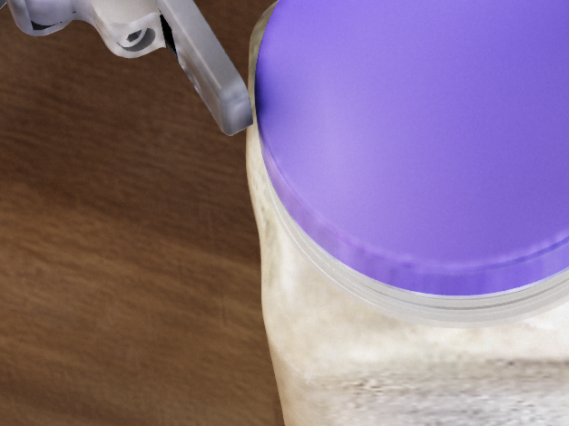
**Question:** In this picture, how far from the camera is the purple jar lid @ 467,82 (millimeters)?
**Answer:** I'd say 940 mm.

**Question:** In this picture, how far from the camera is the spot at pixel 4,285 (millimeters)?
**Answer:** I'd say 1112 mm.

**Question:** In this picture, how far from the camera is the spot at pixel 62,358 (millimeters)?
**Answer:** I'd say 1103 mm.

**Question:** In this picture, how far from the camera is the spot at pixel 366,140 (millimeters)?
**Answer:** I'd say 936 mm.

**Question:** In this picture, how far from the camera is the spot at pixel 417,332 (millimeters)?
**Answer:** I'd say 961 mm.

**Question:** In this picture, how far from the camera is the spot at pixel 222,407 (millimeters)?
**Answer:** I'd say 1094 mm.

